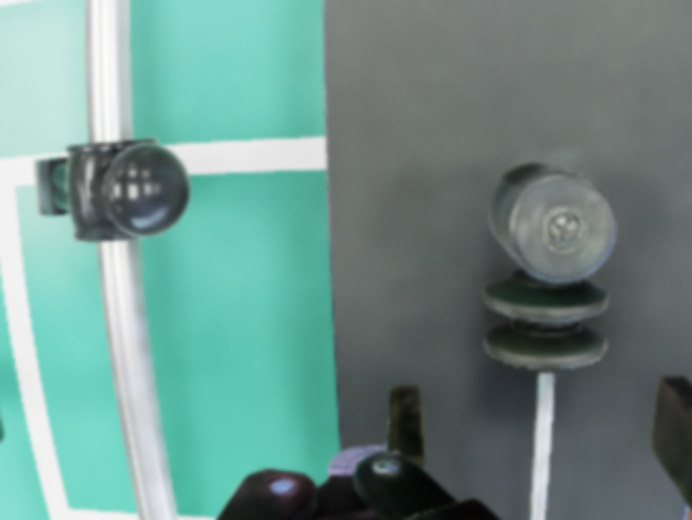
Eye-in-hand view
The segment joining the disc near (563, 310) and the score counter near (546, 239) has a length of 1.7 cm.
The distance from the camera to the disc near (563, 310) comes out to 15.2 cm.
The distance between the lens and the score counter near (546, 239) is 15.1 cm.
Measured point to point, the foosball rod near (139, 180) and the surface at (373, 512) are 13.0 cm apart.
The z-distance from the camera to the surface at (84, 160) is 21.2 cm.
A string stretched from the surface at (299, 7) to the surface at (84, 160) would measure 12.5 cm.
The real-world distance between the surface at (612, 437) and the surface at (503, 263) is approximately 6.7 cm.
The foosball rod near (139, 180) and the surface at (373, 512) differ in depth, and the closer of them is the surface at (373, 512).
